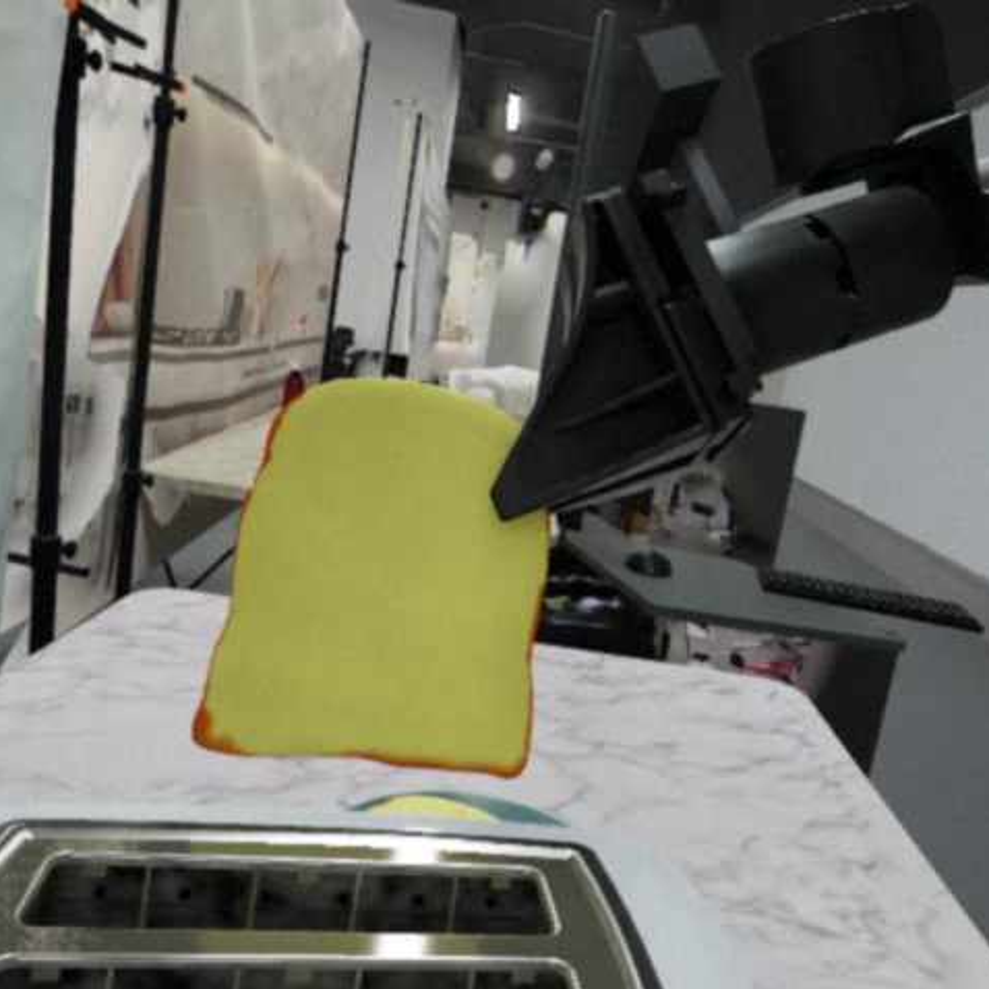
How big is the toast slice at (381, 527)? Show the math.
True size ≈ 13.0 cm
Edges: (359, 759), (396, 380)
Size in the image = √((396 − 359)² + (759 − 380)²) = 381 px
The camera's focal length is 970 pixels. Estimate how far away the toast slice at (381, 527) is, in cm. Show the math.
Depth = focal length × true size ÷ size in the image = 970 × 13.0 ÷ 381 = 33.1 cm
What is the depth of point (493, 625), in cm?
32.6
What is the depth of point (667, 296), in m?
0.348
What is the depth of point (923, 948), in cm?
58.9
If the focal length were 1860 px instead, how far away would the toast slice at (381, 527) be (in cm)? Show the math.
Depth = focal length × true size ÷ size in the image = 1860 × 13.0 ÷ 381 = 63.5 cm
